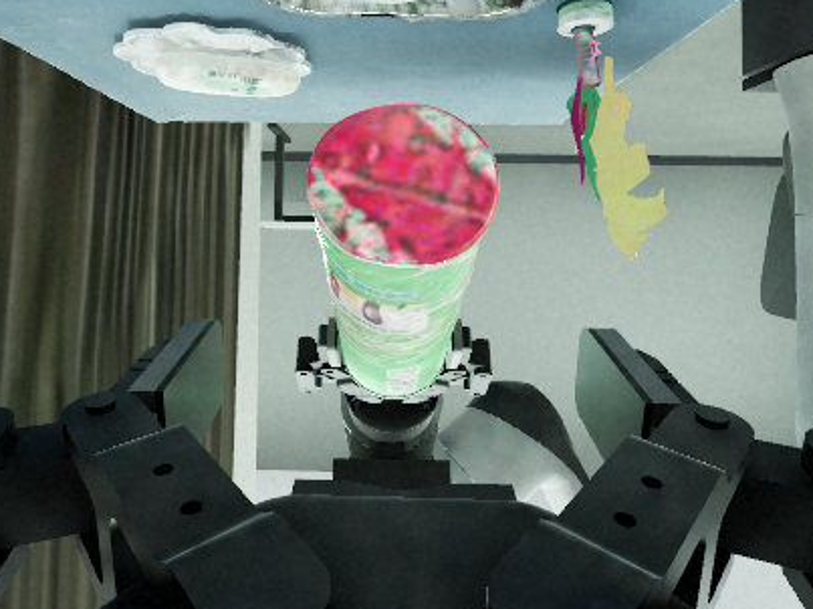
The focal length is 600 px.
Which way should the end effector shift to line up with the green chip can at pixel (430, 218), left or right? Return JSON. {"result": "right"}
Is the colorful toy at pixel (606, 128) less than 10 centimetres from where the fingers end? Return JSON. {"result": false}
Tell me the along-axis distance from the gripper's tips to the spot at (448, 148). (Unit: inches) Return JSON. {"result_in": 3.5}
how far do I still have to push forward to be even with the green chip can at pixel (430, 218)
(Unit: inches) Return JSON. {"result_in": 2.7}
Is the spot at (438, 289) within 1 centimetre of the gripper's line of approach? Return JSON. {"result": false}
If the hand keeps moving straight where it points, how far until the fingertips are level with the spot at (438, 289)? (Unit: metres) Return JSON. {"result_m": 0.082}
